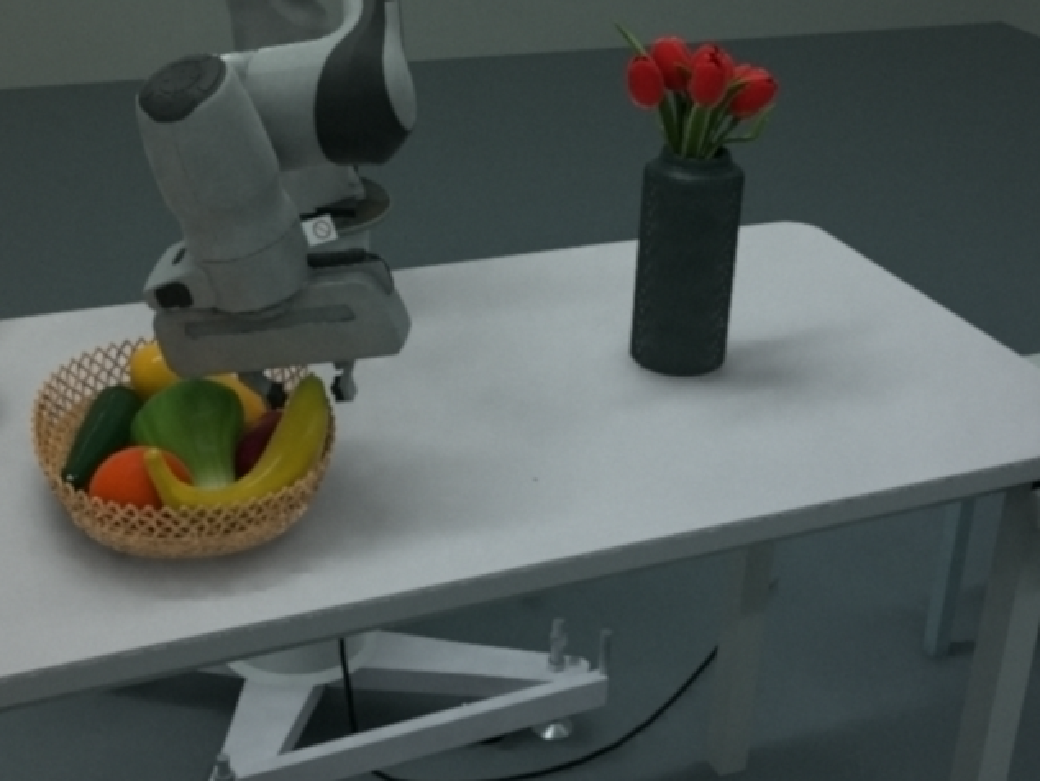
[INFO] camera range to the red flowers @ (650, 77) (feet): 5
